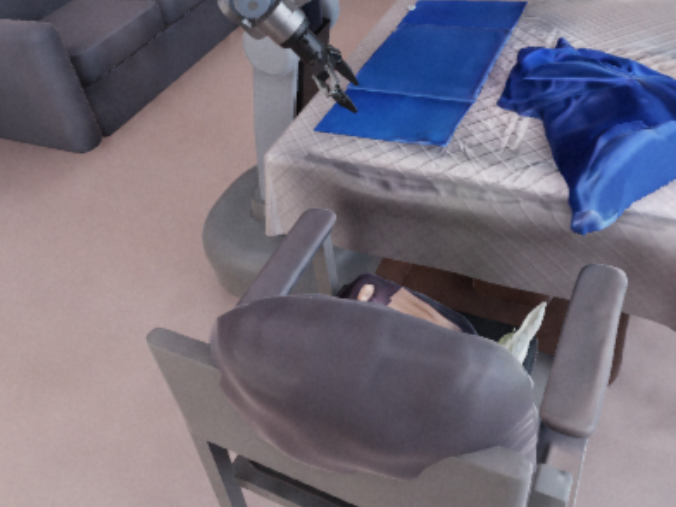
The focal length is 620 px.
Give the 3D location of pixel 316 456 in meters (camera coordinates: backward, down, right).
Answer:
(-0.744, 0.243, -0.028)

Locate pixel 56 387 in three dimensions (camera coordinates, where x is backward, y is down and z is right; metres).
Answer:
(-1.812, 0.407, -0.860)

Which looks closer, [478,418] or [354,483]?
[478,418]

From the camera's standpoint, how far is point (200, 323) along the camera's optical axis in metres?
1.940

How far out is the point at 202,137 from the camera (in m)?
2.769

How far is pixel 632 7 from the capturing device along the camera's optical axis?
1567mm

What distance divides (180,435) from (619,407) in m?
1.128

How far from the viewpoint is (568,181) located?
1113mm

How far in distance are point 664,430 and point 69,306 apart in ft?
5.874

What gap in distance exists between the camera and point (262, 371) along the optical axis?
668 millimetres

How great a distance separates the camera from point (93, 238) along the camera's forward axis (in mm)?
2316

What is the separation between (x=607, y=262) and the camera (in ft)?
3.665

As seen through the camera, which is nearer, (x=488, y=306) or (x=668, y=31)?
(x=668, y=31)

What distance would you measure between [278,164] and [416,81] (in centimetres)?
37.9

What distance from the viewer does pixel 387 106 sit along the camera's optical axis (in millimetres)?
1366

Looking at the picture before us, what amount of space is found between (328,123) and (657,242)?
0.670 m

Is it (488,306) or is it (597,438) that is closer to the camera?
(597,438)
